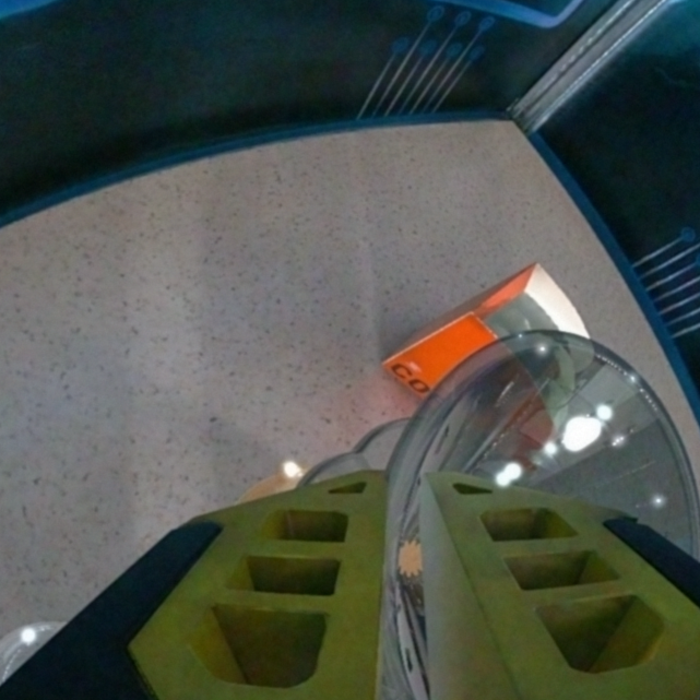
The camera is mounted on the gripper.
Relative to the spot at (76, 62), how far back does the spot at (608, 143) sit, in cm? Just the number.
29.2
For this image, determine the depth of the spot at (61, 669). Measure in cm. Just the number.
2.3
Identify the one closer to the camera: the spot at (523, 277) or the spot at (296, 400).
spot at (523, 277)
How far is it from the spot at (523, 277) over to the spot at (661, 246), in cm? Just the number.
43.0
